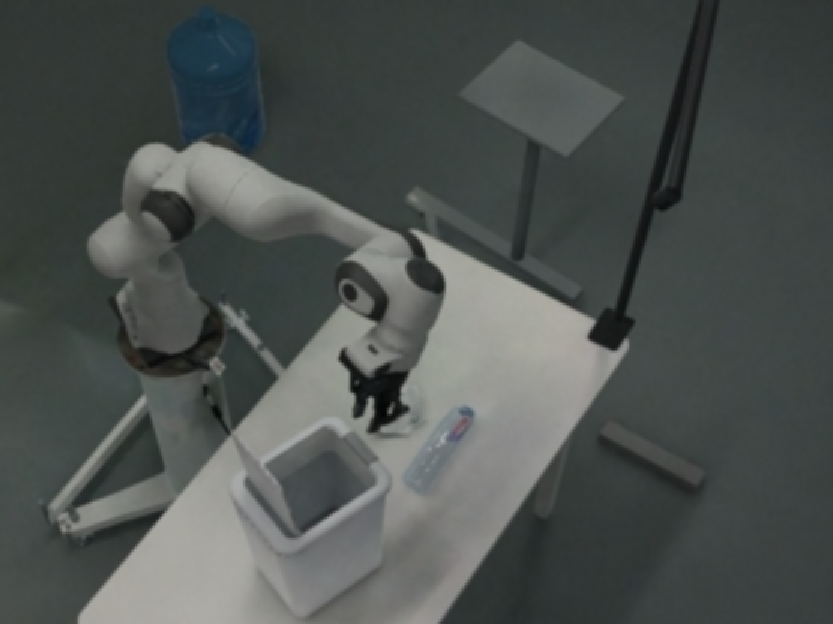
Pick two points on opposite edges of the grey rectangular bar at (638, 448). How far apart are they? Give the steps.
True size ≈ 29.9 cm
Endpoints: (602, 429), (700, 482)
Size in pixels = √((700 - 602)² + (482 - 429)²) = 111 px
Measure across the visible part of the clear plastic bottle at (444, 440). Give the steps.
True size ≈ 20.6 cm
Endpoints: (410, 490), (466, 410)
Size in pixels = √((466 - 410)² + (490 - 410)²) = 98 px
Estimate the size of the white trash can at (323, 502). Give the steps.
True size ≈ 28.9 cm
Endpoints: (244, 532), (391, 477)
Size in pixels = √((391 - 244)² + (532 - 477)²) = 157 px
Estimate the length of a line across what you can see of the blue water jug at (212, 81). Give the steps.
True size ≈ 26.3 cm
Endpoints: (172, 86), (259, 77)
Size in pixels = √((259 - 172)² + (86 - 77)²) = 87 px
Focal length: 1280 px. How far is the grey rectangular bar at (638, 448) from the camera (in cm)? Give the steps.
Depth = focal length × true size / size in pixels = 1280 × 29.9 / 111 = 344.8 cm
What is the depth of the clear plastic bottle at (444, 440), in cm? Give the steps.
Depth = focal length × true size / size in pixels = 1280 × 20.6 / 98 = 269.1 cm
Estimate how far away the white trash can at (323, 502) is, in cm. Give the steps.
Depth = focal length × true size / size in pixels = 1280 × 28.9 / 157 = 235.6 cm
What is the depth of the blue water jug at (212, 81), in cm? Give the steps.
Depth = focal length × true size / size in pixels = 1280 × 26.3 / 87 = 386.9 cm
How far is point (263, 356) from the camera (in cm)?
355.9
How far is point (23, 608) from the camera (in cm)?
329.7
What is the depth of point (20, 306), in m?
3.792
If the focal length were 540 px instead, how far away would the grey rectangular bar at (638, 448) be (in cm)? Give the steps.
Depth = focal length × true size / size in pixels = 540 × 29.9 / 111 = 145.5 cm
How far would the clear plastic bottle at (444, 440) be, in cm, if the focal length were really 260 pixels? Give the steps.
Depth = focal length × true size / size in pixels = 260 × 20.6 / 98 = 54.7 cm
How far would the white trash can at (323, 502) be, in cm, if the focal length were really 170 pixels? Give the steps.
Depth = focal length × true size / size in pixels = 170 × 28.9 / 157 = 31.3 cm
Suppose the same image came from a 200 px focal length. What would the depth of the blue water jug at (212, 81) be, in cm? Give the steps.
Depth = focal length × true size / size in pixels = 200 × 26.3 / 87 = 60.5 cm
